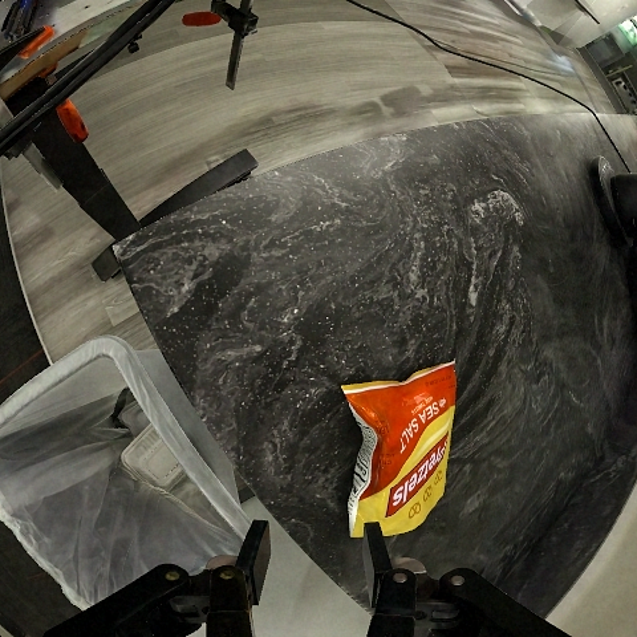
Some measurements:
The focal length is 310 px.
How far must I translate sideways so my jaws align with the chips packet in centimeters?
=> 6.3 cm right
How far should you strafe to line up with the spot at <349, 477> in centimeters?
=> 2.3 cm right
What lateral and vertical jog brings the TCP onto the line toward the spot at <174, 216> in centimeters?
=> 10.2 cm left, then 17.8 cm up
